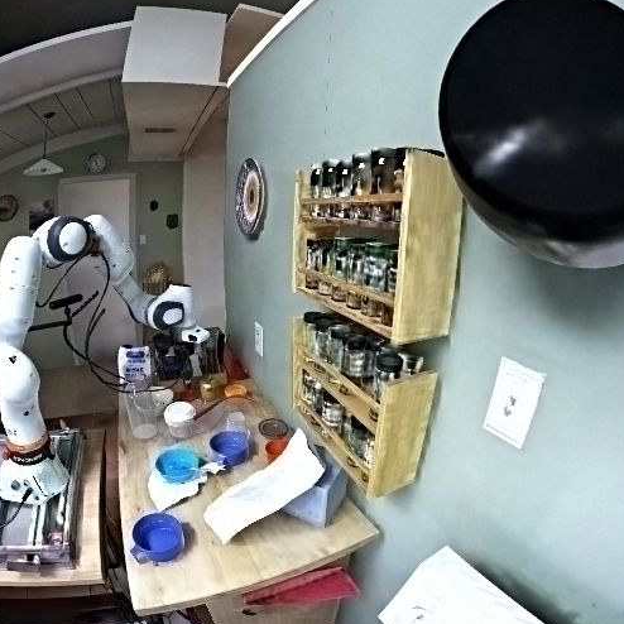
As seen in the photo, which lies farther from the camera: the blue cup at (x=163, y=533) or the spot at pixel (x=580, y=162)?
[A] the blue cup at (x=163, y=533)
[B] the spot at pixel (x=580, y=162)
A

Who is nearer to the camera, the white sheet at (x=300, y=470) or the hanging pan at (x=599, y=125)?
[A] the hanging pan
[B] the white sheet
A

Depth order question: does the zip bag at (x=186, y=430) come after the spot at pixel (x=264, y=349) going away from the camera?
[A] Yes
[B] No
B

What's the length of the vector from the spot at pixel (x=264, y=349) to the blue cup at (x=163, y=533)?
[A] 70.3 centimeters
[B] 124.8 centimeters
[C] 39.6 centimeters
A

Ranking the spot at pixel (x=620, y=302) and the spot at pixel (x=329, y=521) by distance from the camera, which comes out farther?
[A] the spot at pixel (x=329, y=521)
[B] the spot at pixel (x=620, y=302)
A

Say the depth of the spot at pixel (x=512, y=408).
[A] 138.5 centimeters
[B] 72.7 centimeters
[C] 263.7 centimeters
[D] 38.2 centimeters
D

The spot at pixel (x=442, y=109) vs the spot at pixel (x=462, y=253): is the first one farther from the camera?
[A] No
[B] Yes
A

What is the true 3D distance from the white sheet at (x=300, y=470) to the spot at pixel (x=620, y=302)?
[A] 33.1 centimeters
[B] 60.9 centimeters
B

